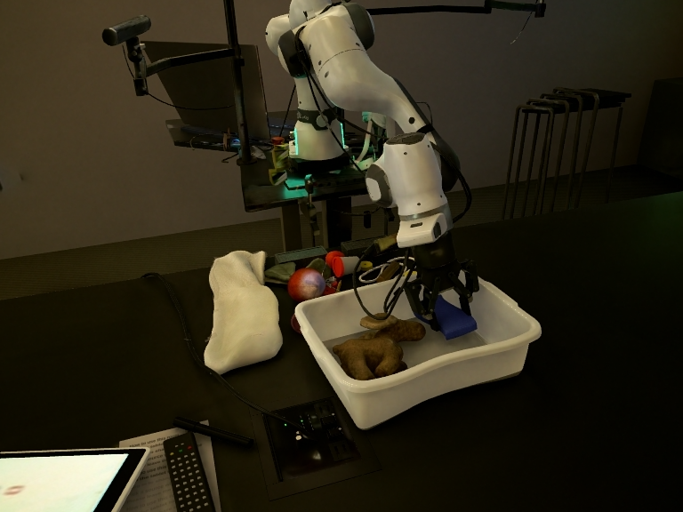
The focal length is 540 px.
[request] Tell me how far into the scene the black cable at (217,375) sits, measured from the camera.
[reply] 89.7 centimeters
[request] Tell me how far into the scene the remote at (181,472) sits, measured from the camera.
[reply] 74.4 centimeters
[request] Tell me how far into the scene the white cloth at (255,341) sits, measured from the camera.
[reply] 97.4 centimeters
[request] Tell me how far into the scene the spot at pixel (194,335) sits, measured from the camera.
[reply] 107.2 centimeters
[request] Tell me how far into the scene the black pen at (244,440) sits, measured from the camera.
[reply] 79.9 centimeters
